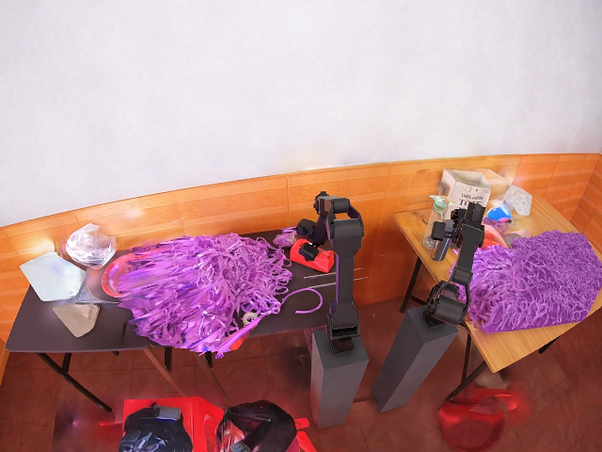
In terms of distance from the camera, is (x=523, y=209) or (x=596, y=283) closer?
(x=596, y=283)

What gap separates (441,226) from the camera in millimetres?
939

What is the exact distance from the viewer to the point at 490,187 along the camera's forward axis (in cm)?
123.8

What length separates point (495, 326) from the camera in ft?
2.957

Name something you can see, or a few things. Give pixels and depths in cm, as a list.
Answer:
- pale angular block (59, 282): 100.6 cm

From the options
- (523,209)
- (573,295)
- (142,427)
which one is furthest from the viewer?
(523,209)

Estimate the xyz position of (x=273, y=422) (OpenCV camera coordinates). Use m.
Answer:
(-0.093, 0.656, 0.894)

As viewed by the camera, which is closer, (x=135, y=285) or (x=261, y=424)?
(x=261, y=424)

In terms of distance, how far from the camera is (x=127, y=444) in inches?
30.96

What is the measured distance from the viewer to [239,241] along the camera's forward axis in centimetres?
116.6

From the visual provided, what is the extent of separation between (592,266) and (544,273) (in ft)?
1.646

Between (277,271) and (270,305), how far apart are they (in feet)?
0.514

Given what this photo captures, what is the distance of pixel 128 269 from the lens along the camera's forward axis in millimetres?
1079

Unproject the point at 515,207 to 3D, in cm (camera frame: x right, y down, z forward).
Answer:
(113.1, -9.7, 136.3)

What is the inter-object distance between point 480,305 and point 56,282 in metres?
1.666

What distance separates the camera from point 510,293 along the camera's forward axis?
0.909 meters

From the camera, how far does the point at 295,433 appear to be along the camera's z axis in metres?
0.889

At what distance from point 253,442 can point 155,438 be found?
0.340 metres
